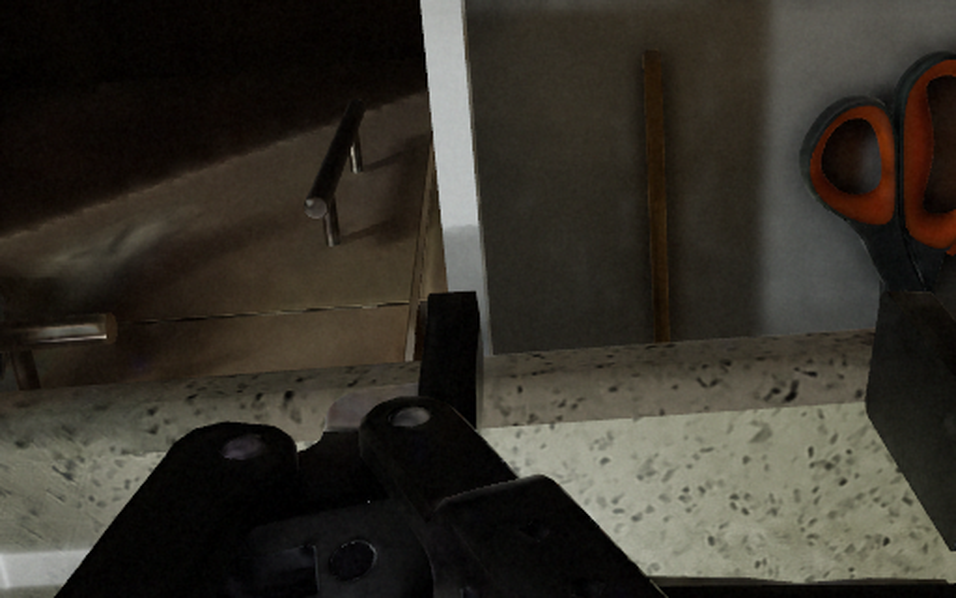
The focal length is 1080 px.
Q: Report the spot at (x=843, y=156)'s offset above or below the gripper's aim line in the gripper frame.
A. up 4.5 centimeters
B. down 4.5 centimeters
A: B.
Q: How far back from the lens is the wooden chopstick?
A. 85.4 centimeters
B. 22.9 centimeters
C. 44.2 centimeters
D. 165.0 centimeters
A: C.
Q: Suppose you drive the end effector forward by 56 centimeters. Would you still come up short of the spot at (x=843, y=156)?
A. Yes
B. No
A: B.
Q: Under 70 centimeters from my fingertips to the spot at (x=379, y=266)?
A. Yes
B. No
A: A.
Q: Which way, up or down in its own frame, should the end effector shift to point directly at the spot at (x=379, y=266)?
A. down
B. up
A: A.
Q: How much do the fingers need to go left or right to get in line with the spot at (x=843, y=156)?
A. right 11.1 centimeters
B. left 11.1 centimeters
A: A.
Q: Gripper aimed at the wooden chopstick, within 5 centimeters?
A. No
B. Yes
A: A.
